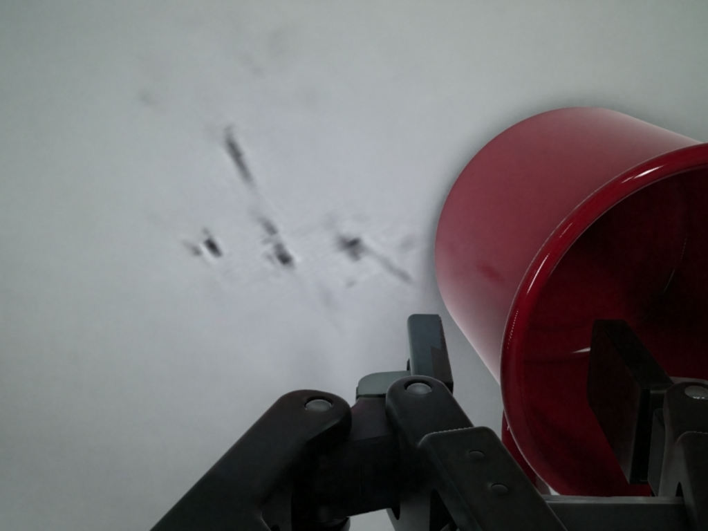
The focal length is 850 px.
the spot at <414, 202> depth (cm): 27.4
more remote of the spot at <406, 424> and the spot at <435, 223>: spot at <435, 223>
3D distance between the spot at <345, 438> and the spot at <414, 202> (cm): 13.5
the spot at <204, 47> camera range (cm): 24.8
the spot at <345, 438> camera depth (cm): 15.1
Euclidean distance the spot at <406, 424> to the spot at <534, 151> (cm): 11.7
